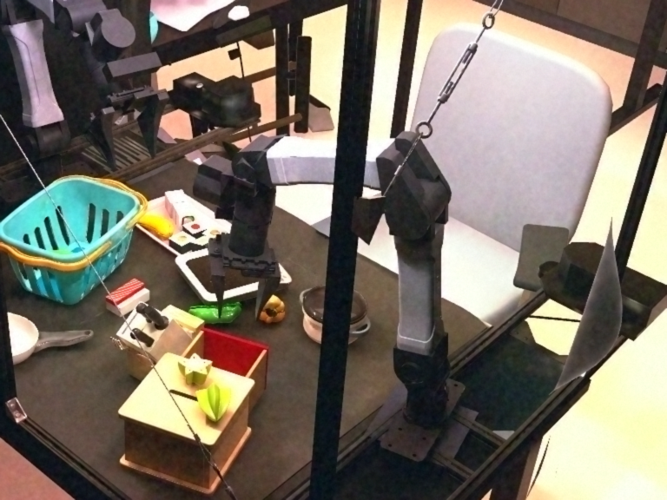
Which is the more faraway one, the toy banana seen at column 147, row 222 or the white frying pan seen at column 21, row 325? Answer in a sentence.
Between the white frying pan seen at column 21, row 325 and the toy banana seen at column 147, row 222, the one that lies farther from the camera is the toy banana.
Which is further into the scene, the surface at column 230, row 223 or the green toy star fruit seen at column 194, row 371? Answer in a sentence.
Of the two, the surface at column 230, row 223 and the green toy star fruit seen at column 194, row 371, the farther is the surface at column 230, row 223.
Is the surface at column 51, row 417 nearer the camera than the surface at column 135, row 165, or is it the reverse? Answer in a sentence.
Checking the surface at column 51, row 417 against the surface at column 135, row 165, the one with less depth is the surface at column 51, row 417.
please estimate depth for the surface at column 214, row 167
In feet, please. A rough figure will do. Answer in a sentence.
The depth of the surface at column 214, row 167 is 5 feet.
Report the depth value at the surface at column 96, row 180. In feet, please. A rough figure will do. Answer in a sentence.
The surface at column 96, row 180 lies at roughly 6 feet from the camera.
